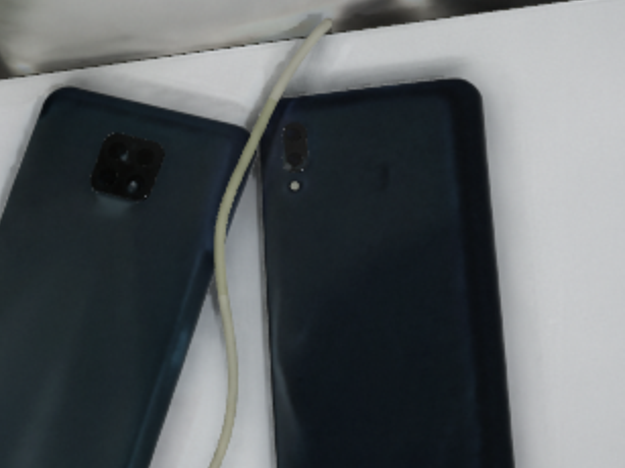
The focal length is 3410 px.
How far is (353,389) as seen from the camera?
1154 mm

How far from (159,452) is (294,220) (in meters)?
0.092

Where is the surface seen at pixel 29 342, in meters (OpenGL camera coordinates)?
(-0.097, -0.037, -1.168)

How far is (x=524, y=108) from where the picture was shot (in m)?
1.192

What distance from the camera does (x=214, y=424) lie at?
116.5 centimetres

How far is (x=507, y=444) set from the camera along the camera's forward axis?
1.146 meters

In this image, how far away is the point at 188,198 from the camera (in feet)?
3.870

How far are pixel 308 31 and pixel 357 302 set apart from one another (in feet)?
0.394

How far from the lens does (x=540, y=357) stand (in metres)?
1.163

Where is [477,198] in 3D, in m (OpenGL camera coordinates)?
(0.057, 0.012, -1.172)

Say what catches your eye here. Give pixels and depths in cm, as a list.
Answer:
- dark phone (23, 391): 116.3 cm
- white charging cable (222, 300): 116.9 cm
- black phone (379, 344): 115.8 cm

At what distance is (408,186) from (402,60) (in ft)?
0.171

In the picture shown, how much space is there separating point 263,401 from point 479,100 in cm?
12.9

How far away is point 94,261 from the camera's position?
3.857ft

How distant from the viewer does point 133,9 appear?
1179mm
